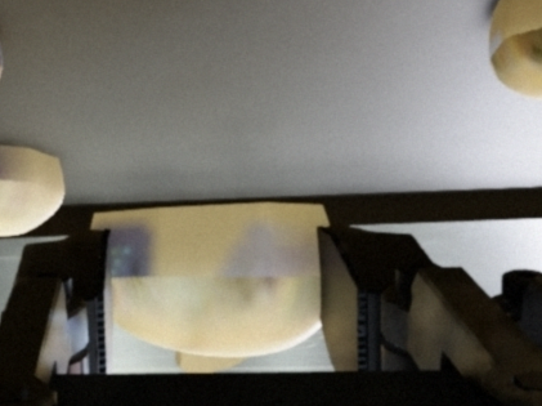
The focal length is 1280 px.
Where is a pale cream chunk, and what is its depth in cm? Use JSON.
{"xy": [268, 293], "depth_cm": 20.4}
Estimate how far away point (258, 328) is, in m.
0.207
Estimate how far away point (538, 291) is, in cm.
15.0
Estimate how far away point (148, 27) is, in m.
0.330
